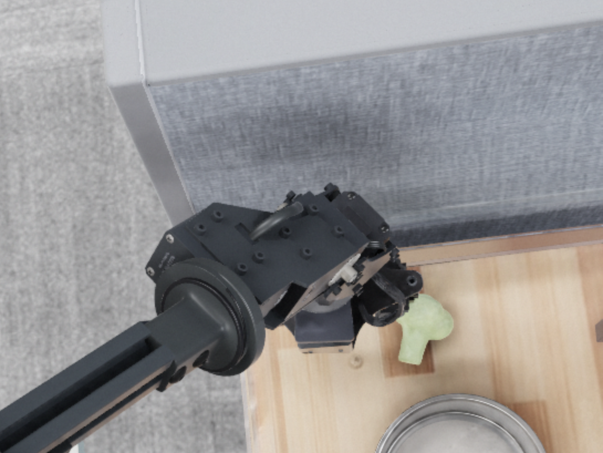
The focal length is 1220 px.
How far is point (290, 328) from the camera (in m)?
0.636
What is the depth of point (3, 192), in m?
1.440
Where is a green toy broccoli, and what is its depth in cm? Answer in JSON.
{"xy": [418, 319], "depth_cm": 70.5}
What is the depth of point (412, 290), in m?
0.629
